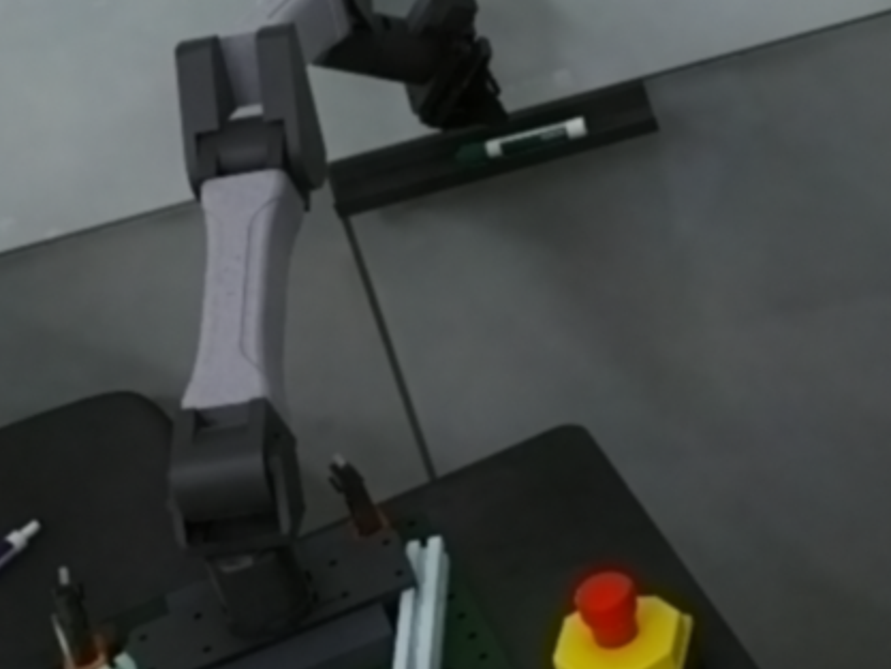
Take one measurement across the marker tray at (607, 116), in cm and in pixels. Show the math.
True size ~ 30.6 cm
Edges: (335, 191), (651, 104)
Size in the image = sqrt((651 - 335)**2 + (191 - 104)**2) = 328 px
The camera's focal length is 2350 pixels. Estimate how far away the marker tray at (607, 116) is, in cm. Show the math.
Distance = focal length * true size / size in the image = 2350 * 30.6 / 328 = 219.2 cm
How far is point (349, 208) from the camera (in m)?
2.150
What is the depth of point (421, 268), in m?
2.281
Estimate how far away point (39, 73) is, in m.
2.132
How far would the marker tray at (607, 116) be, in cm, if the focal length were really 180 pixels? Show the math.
Distance = focal length * true size / size in the image = 180 * 30.6 / 328 = 16.8 cm
